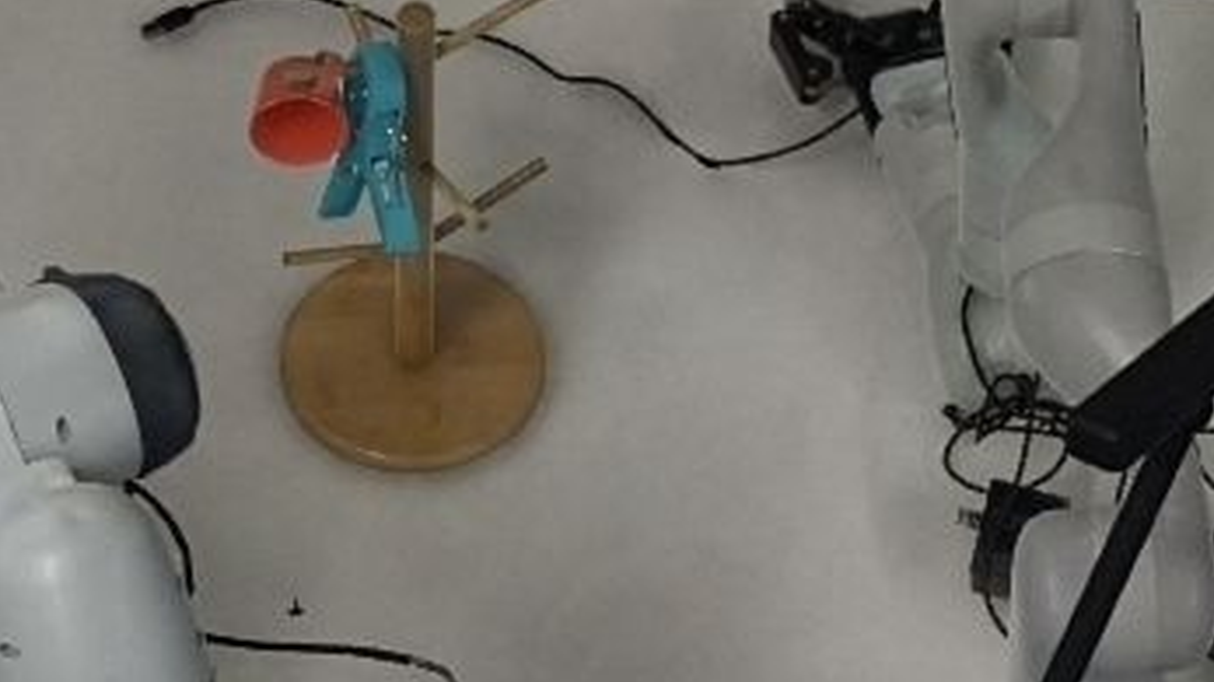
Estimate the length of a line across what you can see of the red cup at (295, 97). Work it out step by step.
True size: about 6.7 cm
Endpoints: (291, 56), (302, 167)
Size in pixels = sqrt((302 - 291)^2 + (167 - 56)^2) = 112 px
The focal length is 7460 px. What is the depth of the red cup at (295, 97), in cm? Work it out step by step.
Depth = focal length * true size / size in pixels = 7460 * 6.7 / 112 = 446.3 cm
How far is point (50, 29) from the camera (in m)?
4.708
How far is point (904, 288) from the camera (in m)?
4.620
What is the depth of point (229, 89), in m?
4.687
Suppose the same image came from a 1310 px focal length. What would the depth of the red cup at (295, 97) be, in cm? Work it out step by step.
Depth = focal length * true size / size in pixels = 1310 * 6.7 / 112 = 78.4 cm
